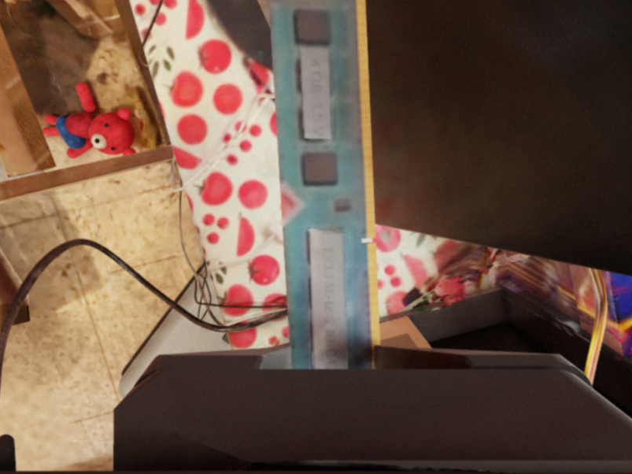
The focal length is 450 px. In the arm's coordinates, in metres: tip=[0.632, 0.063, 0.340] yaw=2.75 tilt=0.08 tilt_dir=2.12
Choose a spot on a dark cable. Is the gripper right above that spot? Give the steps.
Dark cable: at (1, 344)
Spot straight below the gripper: (289, 205)
Error right in the picture ≈ -0.258 m
Error up in the picture ≈ -0.106 m
Picture right, in the arm's axes = (cos(yaw), sin(yaw)) = (cos(2.75), sin(2.75)) = (-0.924, 0.382)
Picture up, in the arm's axes = (-sin(yaw), cos(yaw)) = (-0.382, -0.924)
Move = error right × picture right + error up × picture up = -0.258 × (-0.924, 0.382) + (-0.106) × (-0.382, -0.924) = (0.279, -0.001) m
New position = tip + move = (0.632, 0.063) + (0.279, -0.001) = (0.911, 0.062) m
Length of the move = √(0.279² + (-0.001)²) = 0.279 m
Lined up (within 0.02 m)? 0.279 ≥ 0.02, so no
